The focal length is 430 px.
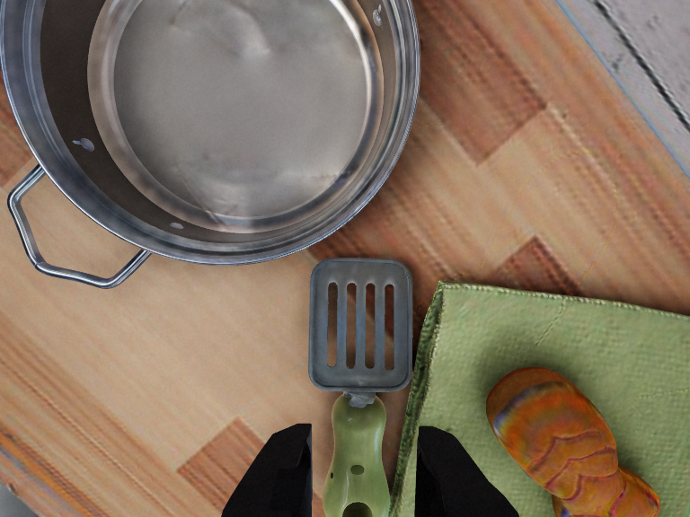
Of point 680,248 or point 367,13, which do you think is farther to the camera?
point 680,248

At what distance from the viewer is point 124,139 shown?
0.14 m

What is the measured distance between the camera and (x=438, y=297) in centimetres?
14.4

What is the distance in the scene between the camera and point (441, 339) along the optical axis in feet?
0.47

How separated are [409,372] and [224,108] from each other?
103 mm

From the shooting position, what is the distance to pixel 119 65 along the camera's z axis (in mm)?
134

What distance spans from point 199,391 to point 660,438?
0.16 metres

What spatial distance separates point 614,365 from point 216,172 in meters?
0.15

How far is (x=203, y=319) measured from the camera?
0.487 feet

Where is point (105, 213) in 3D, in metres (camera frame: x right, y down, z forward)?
(-0.063, -0.012, 0.114)

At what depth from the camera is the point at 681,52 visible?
112 mm

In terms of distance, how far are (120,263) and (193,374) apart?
1.80 inches

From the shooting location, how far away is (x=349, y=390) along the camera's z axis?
0.14 m

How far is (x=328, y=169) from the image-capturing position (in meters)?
0.14

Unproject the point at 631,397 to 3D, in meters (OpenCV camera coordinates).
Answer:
(0.099, 0.048, 0.148)

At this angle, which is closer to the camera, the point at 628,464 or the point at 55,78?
the point at 55,78
